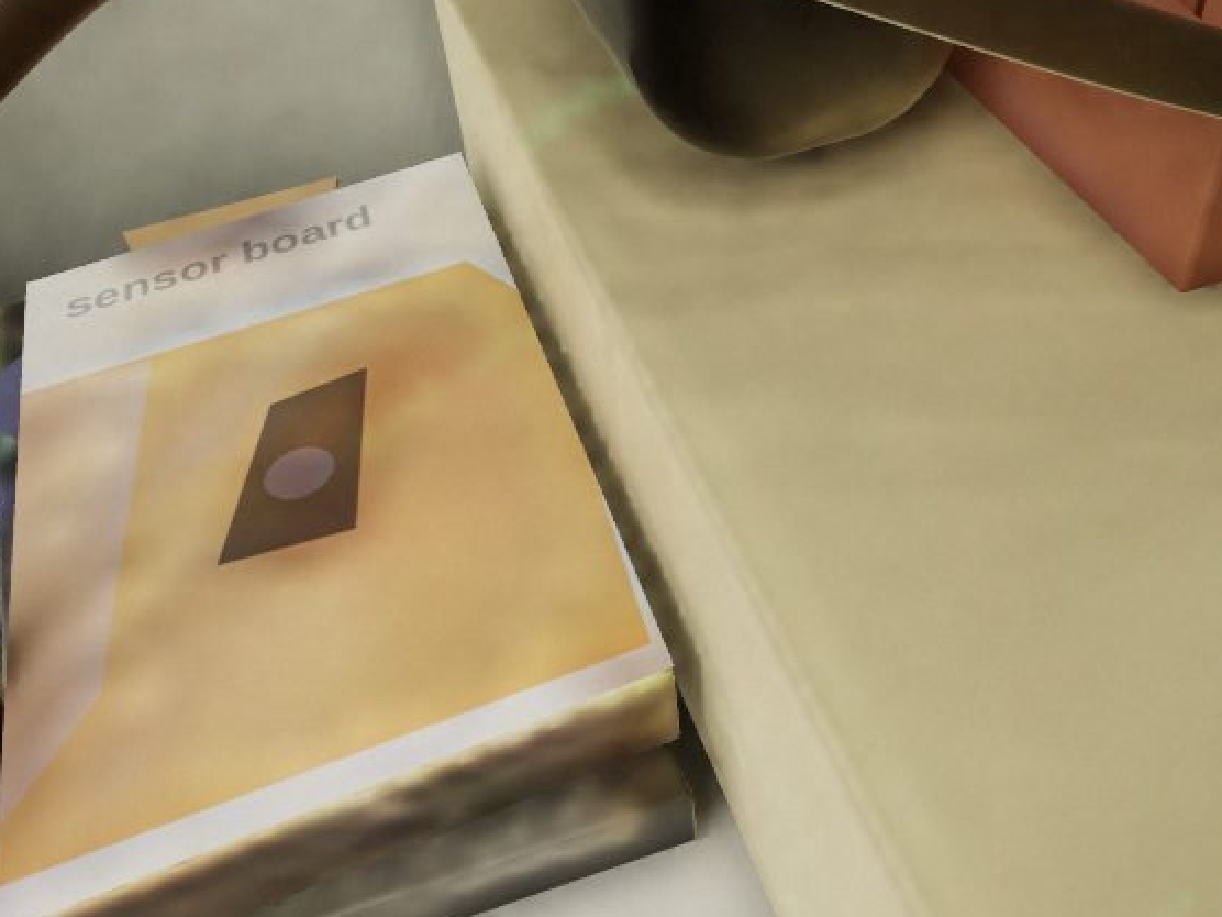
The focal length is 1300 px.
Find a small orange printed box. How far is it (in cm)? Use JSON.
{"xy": [310, 636], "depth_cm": 17.2}
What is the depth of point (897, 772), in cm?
11.4
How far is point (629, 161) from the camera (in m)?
0.183
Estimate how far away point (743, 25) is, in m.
0.152
